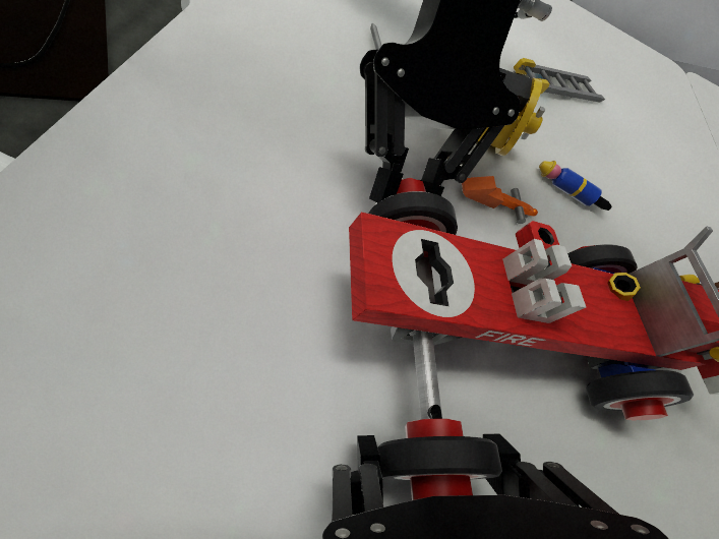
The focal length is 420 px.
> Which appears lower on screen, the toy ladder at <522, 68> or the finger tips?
The finger tips.
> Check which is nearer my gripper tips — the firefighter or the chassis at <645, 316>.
The chassis.
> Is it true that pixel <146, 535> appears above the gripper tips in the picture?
No.
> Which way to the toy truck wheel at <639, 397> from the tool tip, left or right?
Right.
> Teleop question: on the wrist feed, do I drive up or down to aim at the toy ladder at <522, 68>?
Up.
